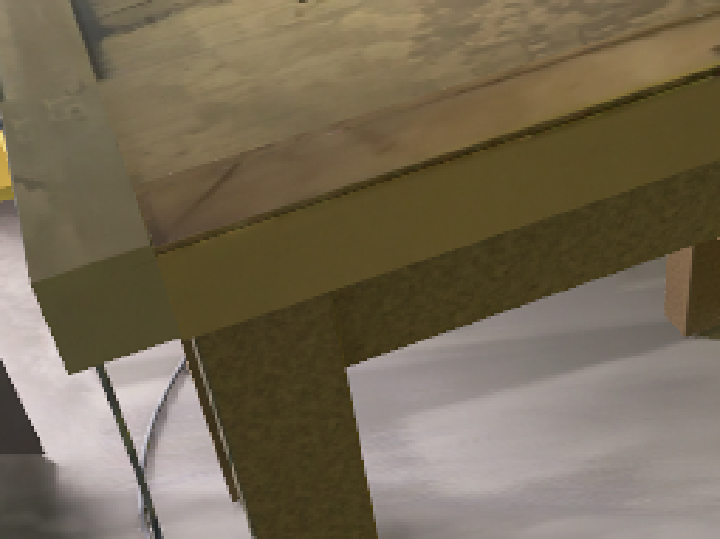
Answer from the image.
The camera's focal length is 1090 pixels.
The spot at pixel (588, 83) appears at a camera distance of 11.5 inches.
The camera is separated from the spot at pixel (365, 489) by 15.9 inches.
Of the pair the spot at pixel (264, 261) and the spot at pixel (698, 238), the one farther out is the spot at pixel (698, 238).
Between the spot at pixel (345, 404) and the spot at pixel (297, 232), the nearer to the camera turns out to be the spot at pixel (297, 232).
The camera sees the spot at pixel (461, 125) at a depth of 11.2 inches.
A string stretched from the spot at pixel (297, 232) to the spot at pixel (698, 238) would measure 7.3 inches.
